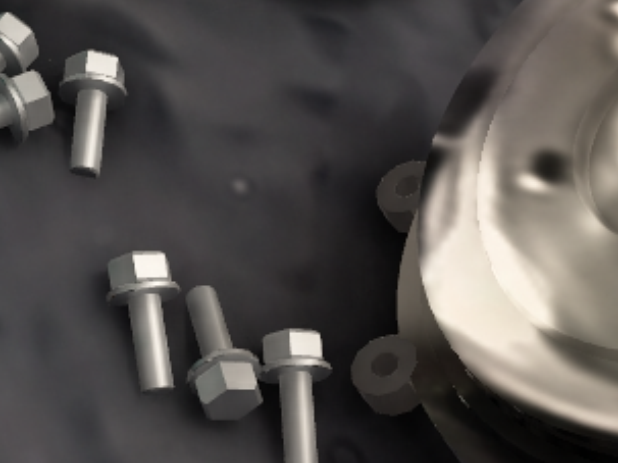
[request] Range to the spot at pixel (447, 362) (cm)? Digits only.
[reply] 27.6
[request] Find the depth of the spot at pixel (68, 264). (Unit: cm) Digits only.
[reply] 28.0
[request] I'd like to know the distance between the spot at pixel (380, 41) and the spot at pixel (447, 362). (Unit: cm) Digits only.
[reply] 10.2
